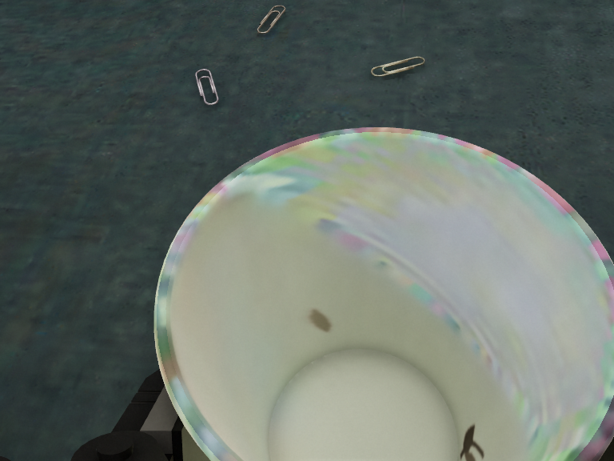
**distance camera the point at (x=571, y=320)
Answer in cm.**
around 10.0 centimeters

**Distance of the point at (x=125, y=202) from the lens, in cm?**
around 22.3 centimeters

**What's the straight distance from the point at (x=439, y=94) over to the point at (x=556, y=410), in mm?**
around 190 millimeters

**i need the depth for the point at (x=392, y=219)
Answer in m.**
around 0.131 meters

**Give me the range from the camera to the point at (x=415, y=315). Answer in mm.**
around 152 millimeters

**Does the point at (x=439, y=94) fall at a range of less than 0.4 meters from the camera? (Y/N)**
Y

